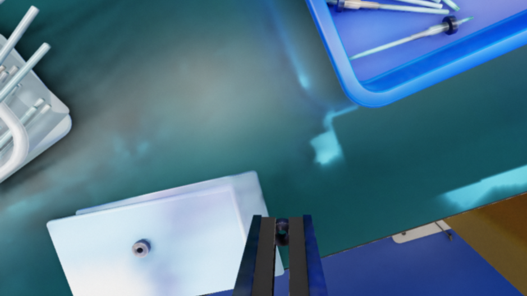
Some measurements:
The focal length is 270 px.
(1) Report the horizontal and vertical correction that brings the gripper in line with the pins seen at column 12, row 84. Report lengths in mm.
Solution: 154 left and 74 up
(2) Is the pins seen at column 12, row 84 beyond where the jaws end up after a 18 mm advance along their pointing direction? (yes/no)
Solution: yes
